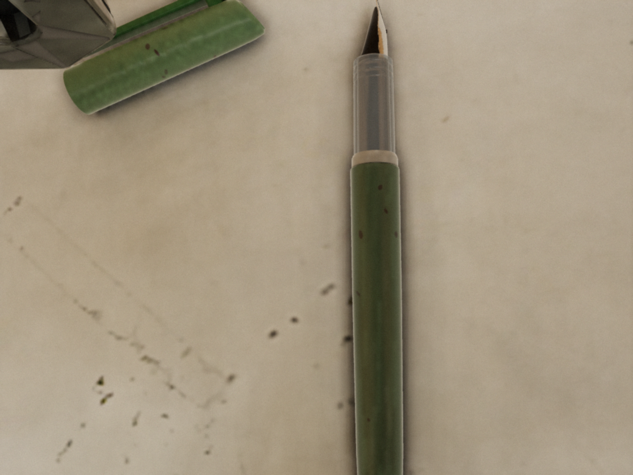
range to the green pen cap @ (132, 71) (cm):
16.4
depth to point (142, 407) (cm):
16.2
point (557, 219) distance from lens (cm):
14.8
viewer distance to point (280, 408) (cm):
15.5
point (432, 83) depth value (cm):
15.9
depth reading for point (433, 225) (cm):
15.4
point (463, 200) camera depth (cm):
15.3
